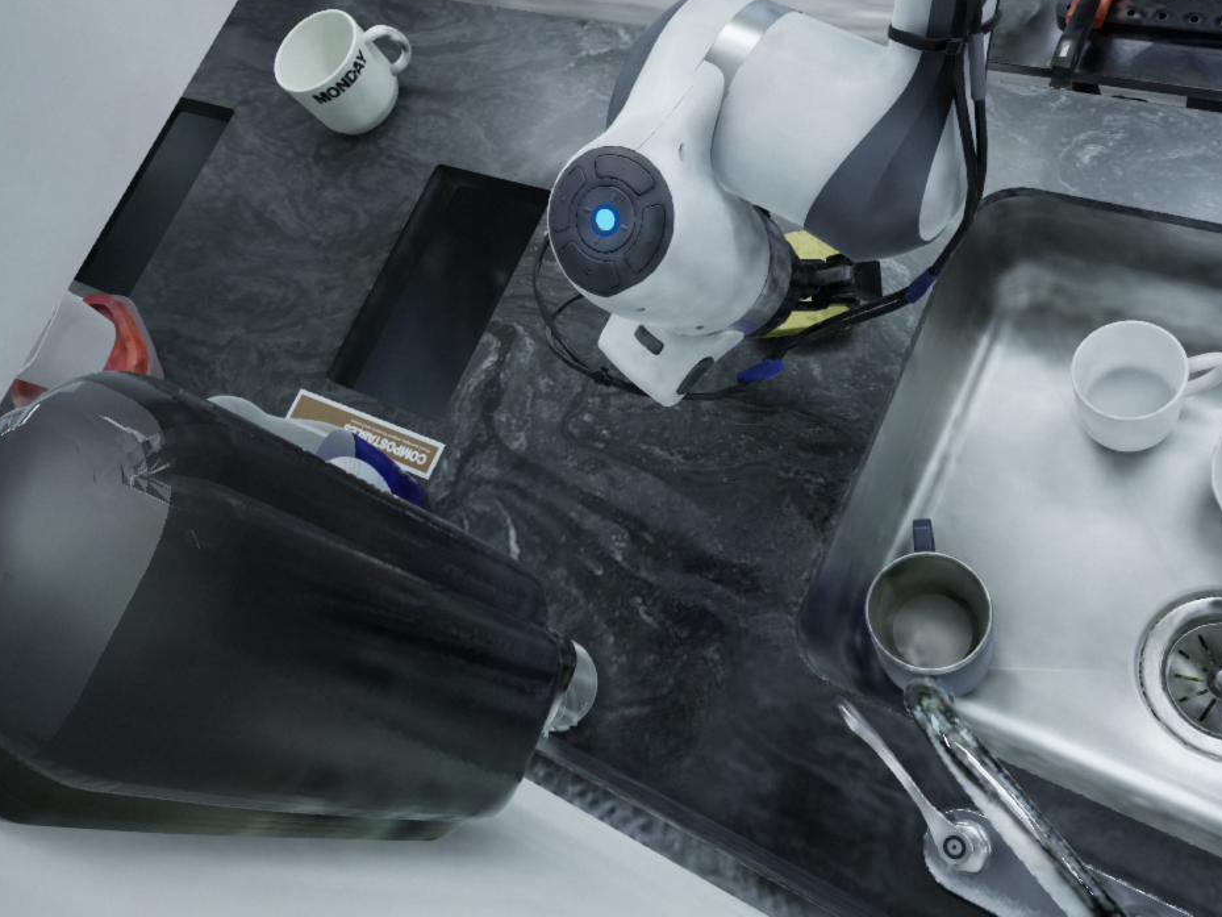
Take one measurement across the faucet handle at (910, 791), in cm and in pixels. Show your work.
Physical size ≈ 11.6 cm
Endpoints: (835, 697), (966, 861)
Size in the image = √((966 - 835)² + (861 - 697)²) = 210 px
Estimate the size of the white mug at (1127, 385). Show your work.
Physical size ≈ 9.6 cm
Endpoints: (1085, 428), (1175, 338)
Size in the image = √((1175 - 1085)² + (428 - 338)²) = 127 px
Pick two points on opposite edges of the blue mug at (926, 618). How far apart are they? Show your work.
Physical size ≈ 9.4 cm
Endpoints: (880, 659), (977, 575)
Size in the image = √((977 - 880)² + (659 - 575)²) = 128 px
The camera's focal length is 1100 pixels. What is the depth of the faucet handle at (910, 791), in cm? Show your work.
Depth = focal length × physical size / size in the image = 1100 × 11.6 / 210 = 60.8 cm
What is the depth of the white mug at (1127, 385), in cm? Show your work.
Depth = focal length × physical size / size in the image = 1100 × 9.6 / 127 = 83.1 cm
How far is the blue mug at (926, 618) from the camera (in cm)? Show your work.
Depth = focal length × physical size / size in the image = 1100 × 9.4 / 128 = 80.8 cm
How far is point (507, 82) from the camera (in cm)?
106.7
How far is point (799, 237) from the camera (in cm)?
85.8
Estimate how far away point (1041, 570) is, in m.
0.863
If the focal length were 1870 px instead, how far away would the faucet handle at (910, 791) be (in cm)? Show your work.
Depth = focal length × physical size / size in the image = 1870 × 11.6 / 210 = 103.3 cm
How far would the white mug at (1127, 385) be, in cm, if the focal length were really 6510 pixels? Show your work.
Depth = focal length × physical size / size in the image = 6510 × 9.6 / 127 = 492.1 cm
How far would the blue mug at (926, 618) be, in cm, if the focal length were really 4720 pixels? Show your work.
Depth = focal length × physical size / size in the image = 4720 × 9.4 / 128 = 346.6 cm
